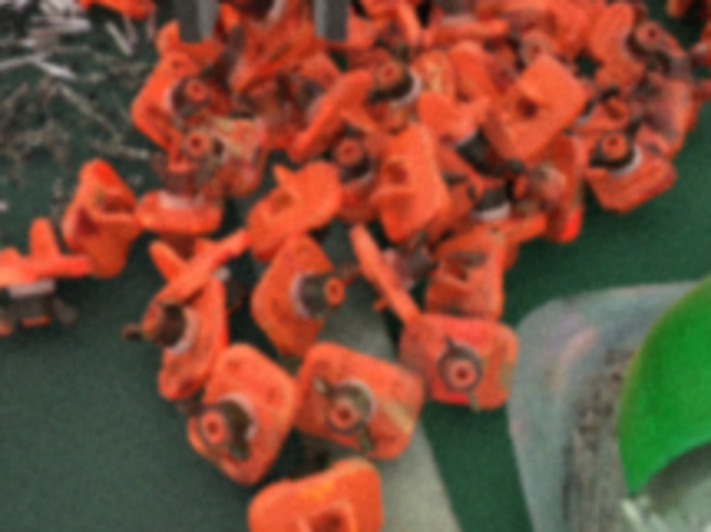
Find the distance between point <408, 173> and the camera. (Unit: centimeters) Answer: 31.0 centimetres
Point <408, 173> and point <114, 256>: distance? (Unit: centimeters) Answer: 9.9 centimetres
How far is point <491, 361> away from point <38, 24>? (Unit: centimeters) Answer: 23.3 centimetres
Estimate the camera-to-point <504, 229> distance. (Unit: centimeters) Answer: 32.3 centimetres
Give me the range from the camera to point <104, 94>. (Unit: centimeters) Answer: 36.7 centimetres
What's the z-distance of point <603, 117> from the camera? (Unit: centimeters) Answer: 36.4 centimetres
